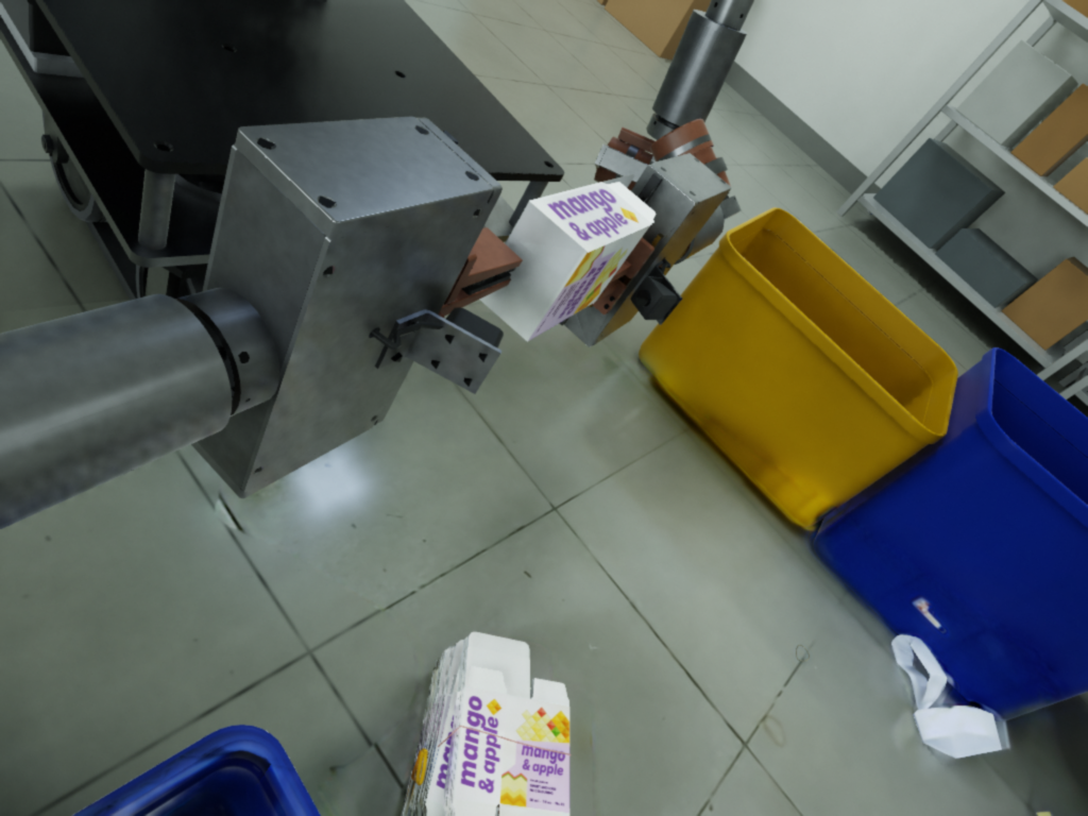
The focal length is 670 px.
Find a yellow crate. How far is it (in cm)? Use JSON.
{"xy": [870, 391], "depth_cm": 107.7}
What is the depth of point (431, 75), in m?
0.803
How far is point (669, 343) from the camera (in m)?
1.284
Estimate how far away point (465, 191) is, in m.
0.233
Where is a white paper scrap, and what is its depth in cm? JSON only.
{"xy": [941, 731], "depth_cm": 103.7}
